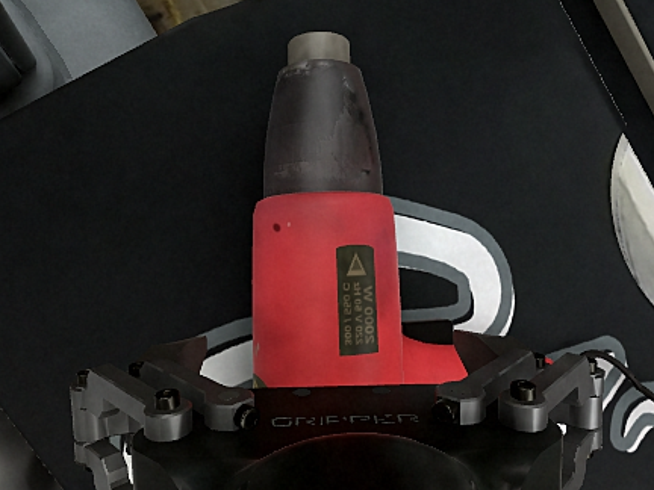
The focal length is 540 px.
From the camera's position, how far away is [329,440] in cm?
8.9

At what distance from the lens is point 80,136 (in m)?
0.28

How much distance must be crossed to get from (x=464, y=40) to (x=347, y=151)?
0.497 feet

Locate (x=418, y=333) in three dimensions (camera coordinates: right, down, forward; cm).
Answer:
(4.8, 4.7, 28.8)

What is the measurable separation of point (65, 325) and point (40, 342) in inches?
0.56

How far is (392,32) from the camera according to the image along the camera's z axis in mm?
330

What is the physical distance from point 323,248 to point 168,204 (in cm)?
10.1

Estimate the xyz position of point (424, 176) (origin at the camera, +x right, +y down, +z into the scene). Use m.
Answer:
(0.060, -0.043, 0.333)

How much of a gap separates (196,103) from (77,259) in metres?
0.10

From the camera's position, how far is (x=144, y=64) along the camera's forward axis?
0.29m

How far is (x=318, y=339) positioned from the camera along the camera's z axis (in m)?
0.24

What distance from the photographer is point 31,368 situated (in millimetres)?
269

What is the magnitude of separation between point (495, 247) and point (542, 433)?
0.24 metres

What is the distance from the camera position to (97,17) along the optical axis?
30.26 inches

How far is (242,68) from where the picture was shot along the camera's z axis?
0.993 ft

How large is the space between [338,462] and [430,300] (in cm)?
25.8

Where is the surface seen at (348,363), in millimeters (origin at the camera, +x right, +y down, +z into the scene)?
(9, 52, 237)

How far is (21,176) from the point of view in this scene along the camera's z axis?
26.9cm
